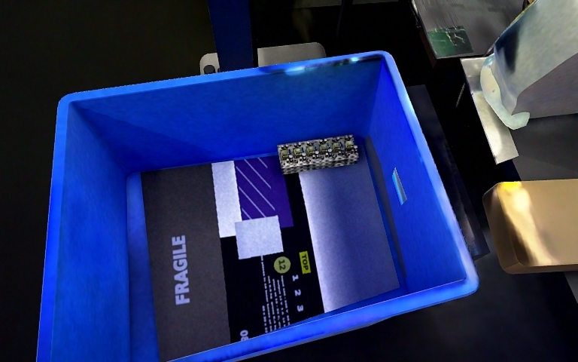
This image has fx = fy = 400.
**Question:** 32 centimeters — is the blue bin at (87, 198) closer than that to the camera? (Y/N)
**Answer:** N

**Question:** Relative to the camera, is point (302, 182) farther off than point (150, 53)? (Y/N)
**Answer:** N

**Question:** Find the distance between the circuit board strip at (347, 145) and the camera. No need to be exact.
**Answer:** 102 centimeters or so.

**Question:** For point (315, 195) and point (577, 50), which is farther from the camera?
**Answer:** Point (315, 195) is the farther one.

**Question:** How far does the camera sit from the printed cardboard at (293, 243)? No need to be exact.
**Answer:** 97 centimeters or so.

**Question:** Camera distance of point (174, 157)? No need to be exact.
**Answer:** Somewhere near 101 centimeters.

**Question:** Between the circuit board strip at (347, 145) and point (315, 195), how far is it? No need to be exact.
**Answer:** roughly 15 centimeters

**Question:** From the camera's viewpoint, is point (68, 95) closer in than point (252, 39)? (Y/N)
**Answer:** Y

